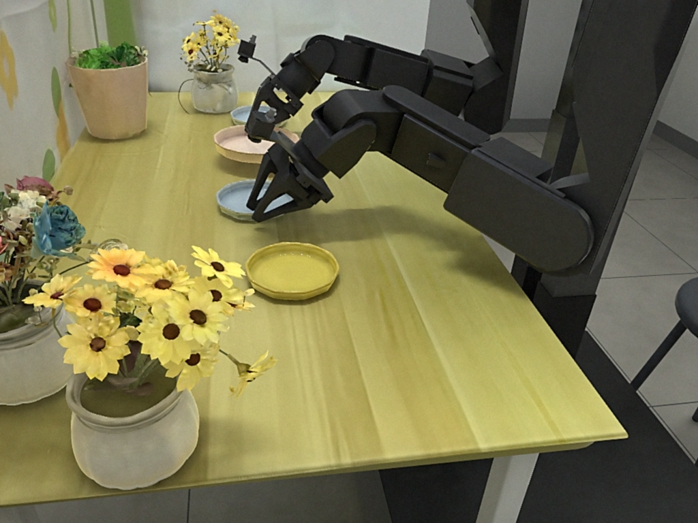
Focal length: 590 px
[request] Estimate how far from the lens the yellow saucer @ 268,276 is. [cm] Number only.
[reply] 68.5
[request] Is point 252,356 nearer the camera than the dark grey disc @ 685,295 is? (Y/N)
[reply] Y
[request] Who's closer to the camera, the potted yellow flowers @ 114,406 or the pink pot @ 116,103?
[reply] potted yellow flowers
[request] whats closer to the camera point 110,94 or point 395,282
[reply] point 395,282
